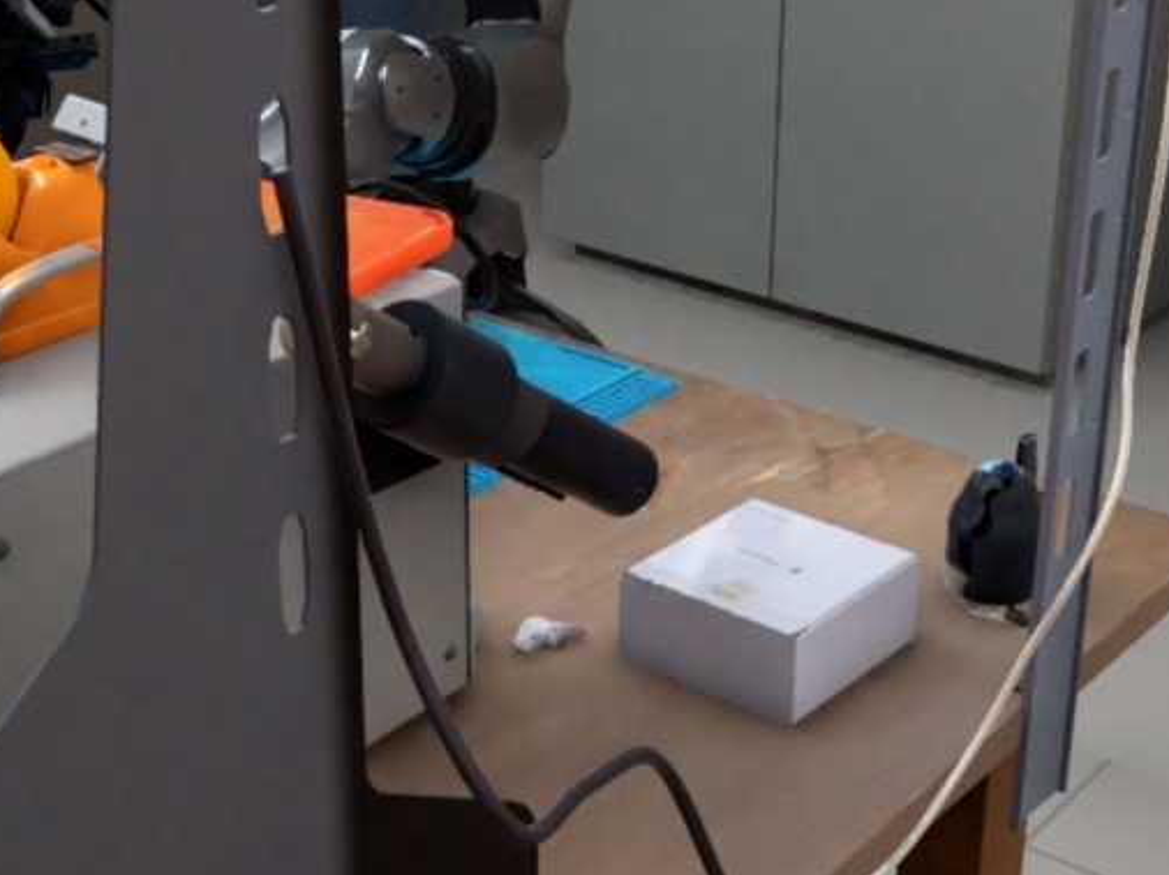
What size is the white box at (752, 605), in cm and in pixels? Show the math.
Physical size ≈ 10.6 cm
Endpoints: (637, 565), (891, 654)
Size in the image = √((891 - 637)² + (654 - 565)²) = 269 px
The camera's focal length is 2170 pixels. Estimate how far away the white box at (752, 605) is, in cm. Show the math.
Distance = focal length · physical size / size in the image = 2170 · 10.6 / 269 = 85.5 cm
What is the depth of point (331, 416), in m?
0.52
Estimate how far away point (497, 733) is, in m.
0.80
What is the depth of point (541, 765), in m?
0.78
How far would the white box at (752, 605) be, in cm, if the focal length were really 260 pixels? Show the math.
Distance = focal length · physical size / size in the image = 260 · 10.6 / 269 = 10.2 cm
